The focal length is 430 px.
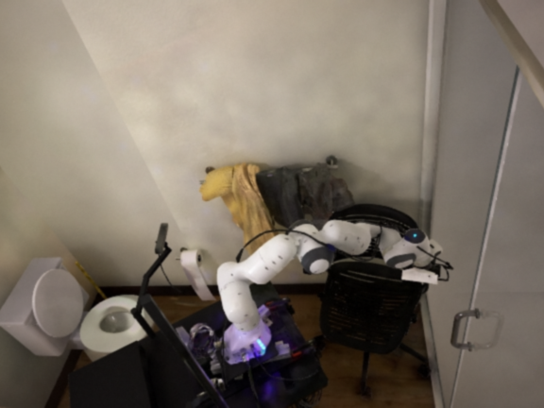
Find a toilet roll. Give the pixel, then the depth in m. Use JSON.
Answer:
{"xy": [200, 285], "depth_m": 2.690}

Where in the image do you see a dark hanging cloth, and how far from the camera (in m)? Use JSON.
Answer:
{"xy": [321, 197], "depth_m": 2.023}

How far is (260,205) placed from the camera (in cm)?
208.8

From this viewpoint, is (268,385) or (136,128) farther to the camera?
(136,128)

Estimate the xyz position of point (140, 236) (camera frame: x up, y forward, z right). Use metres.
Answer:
(-0.202, 2.617, -0.819)

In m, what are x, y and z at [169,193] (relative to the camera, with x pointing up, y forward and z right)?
(0.059, 2.315, -0.562)

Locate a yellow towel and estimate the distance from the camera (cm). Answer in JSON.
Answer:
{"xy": [243, 196], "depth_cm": 207.6}

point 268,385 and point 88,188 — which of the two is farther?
point 88,188

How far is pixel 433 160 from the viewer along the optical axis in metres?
1.972

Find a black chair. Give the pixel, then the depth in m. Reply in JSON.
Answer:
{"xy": [369, 324], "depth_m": 2.110}

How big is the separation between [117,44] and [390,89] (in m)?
1.129

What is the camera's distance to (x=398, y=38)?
63.03 inches

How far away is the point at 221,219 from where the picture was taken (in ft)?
7.943

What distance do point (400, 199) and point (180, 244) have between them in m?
1.320

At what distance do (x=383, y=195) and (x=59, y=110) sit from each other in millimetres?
1635

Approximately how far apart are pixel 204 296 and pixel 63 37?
1.727m

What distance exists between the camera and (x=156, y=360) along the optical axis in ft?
6.146

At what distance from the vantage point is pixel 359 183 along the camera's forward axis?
2120 millimetres

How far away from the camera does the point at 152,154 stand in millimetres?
2130

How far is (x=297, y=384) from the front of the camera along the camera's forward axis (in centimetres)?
167.6

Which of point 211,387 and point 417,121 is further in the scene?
point 417,121
